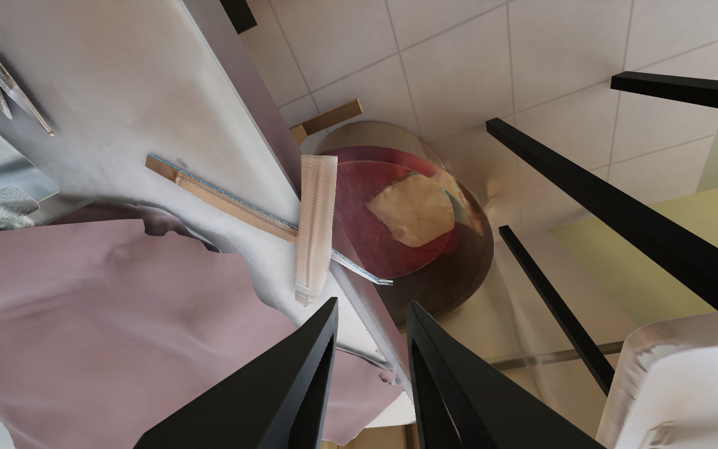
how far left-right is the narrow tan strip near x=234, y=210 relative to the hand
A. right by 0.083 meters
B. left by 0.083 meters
B. left by 0.083 meters
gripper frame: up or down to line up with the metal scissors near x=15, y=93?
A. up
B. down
A. up
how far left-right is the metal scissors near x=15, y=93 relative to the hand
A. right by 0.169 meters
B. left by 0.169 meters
B. left by 0.169 meters
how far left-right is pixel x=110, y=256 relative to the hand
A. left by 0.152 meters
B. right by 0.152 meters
A. left by 0.152 meters
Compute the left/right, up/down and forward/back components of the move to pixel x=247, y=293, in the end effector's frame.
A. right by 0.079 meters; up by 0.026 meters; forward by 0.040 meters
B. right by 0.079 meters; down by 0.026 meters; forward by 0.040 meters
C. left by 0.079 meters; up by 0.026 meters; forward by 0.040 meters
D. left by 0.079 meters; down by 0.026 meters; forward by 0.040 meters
D. left by 0.079 meters; down by 0.026 meters; forward by 0.040 meters
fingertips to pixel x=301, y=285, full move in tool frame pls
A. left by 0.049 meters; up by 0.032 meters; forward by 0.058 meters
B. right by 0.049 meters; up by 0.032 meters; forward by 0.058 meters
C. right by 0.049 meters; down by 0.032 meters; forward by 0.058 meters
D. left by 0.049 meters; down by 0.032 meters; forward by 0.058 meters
D. left by 0.049 meters; down by 0.032 meters; forward by 0.058 meters
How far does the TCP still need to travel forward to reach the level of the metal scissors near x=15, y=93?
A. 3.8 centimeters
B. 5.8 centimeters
A. 3.8 centimeters
